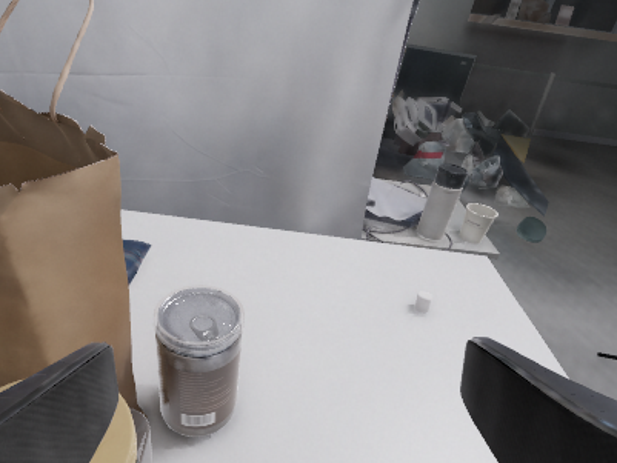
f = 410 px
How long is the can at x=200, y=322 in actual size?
Somewhere around 5.3 inches.
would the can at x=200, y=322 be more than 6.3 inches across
No
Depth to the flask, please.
Depth: 39.3 inches.
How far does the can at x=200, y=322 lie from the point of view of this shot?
The can at x=200, y=322 sits about 12.7 inches away.
